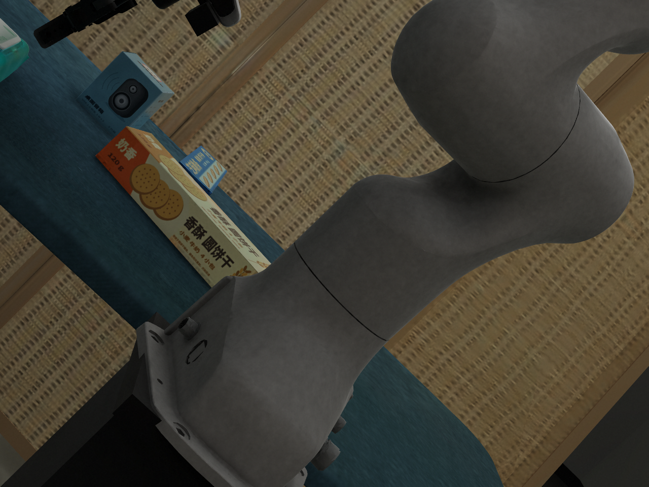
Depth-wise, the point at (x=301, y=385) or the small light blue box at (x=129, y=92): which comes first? The point at (x=301, y=385)
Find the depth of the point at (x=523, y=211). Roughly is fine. Approximately 100 centimeters
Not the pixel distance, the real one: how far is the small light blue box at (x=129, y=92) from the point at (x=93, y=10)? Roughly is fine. Approximately 27 centimeters
